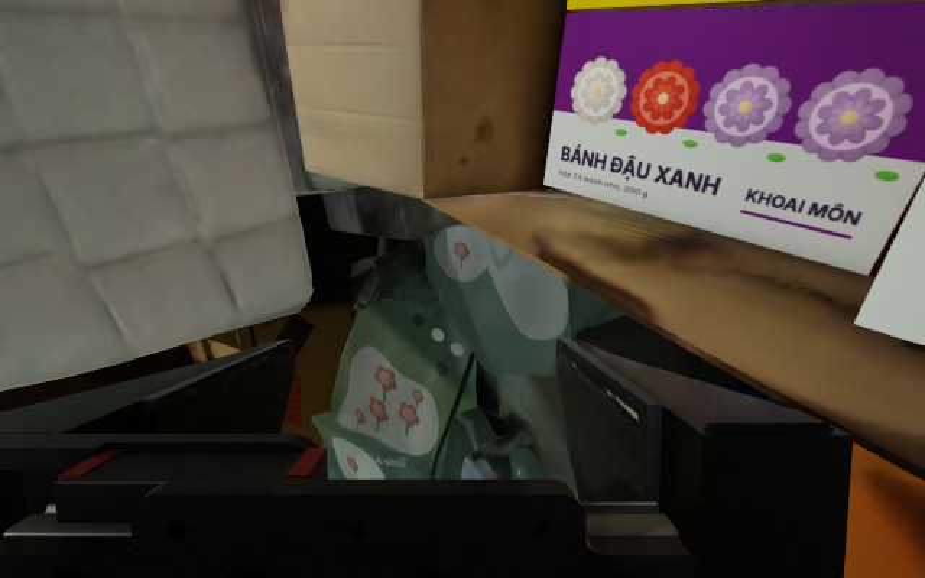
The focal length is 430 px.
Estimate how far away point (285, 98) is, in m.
0.477
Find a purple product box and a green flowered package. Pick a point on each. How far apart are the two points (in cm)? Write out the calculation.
Purple product box: pixel (818, 124), depth ≈ 24.5 cm
Green flowered package: pixel (422, 370), depth ≈ 73.2 cm
Difference across the image ≈ 35.4 cm
Depth difference = 73.2 − 24.5 = 48.7 cm
Straight-line distance = √(difference across the image² + depth difference²) = √(35.4² + 48.7²) = 60.2 cm
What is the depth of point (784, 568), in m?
0.066
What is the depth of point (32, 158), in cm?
35.9
